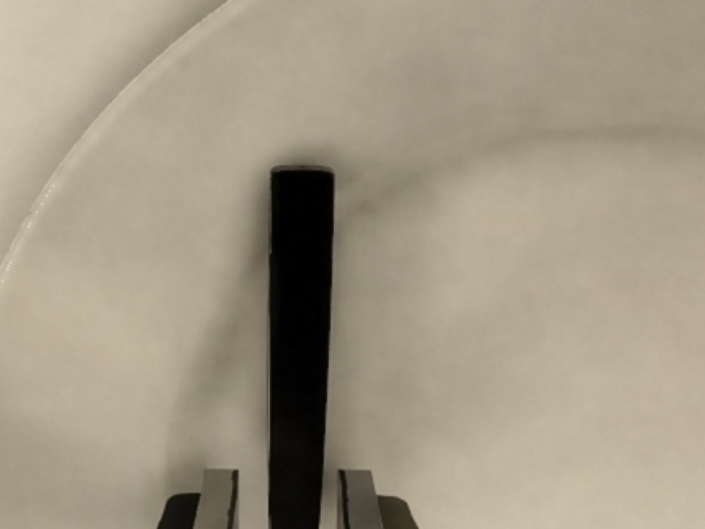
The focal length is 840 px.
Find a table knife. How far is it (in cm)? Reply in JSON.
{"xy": [303, 203], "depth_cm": 14.6}
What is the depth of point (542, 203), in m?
0.161
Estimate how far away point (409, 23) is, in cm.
13.2
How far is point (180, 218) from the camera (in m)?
0.149
